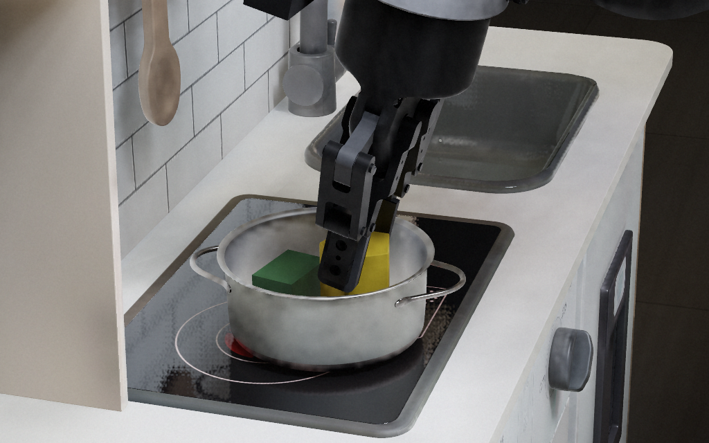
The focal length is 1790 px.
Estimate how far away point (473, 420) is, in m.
0.94
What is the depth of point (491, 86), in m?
1.44
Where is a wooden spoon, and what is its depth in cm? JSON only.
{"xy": [155, 68], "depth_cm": 107.1}
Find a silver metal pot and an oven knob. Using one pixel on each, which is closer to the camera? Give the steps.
Silver metal pot: at (301, 347), depth ≈ 96.9 cm
Oven knob: at (578, 347), depth ≈ 113.3 cm
Depths: 96.9 < 113.3
Answer: silver metal pot
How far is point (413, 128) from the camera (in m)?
0.93
